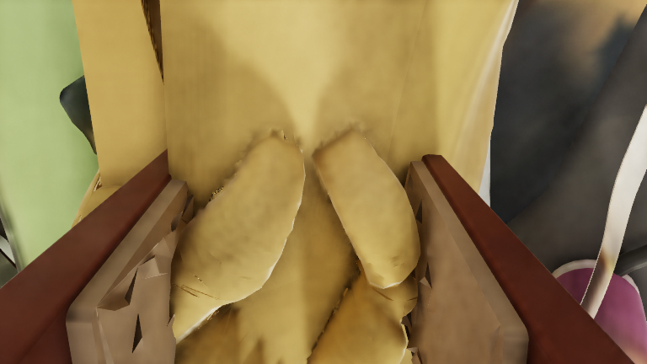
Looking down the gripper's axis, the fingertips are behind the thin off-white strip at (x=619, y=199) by 31mm.
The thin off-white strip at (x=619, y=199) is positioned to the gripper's right.
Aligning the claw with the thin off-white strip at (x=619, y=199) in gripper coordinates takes 77mm to the right and 13mm down.
